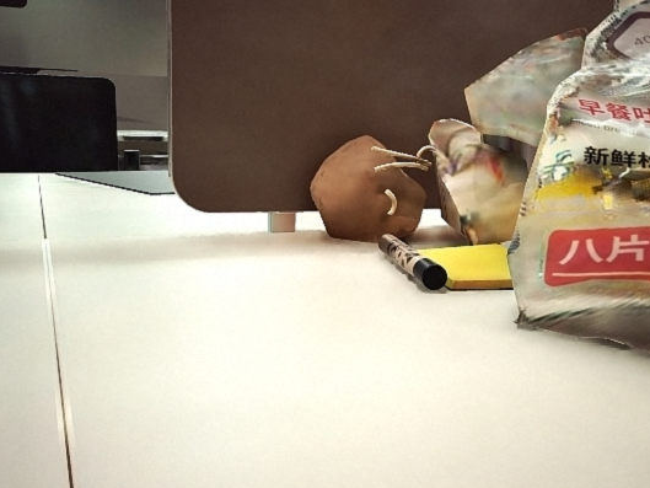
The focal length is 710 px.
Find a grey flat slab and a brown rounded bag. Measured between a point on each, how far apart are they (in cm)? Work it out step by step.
Grey flat slab: pixel (112, 178), depth ≈ 110.6 cm
Brown rounded bag: pixel (374, 193), depth ≈ 59.9 cm
Gap across the image ≈ 40.5 cm
Depth gap = 110.6 − 59.9 = 50.7 cm
Distance = √(gap across the image² + depth gap²) = √(40.5² + 50.7²) = 64.9 cm
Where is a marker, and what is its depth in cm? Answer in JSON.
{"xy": [419, 269], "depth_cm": 44.1}
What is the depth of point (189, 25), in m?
0.581
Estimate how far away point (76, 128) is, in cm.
149.0
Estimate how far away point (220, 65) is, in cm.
59.7
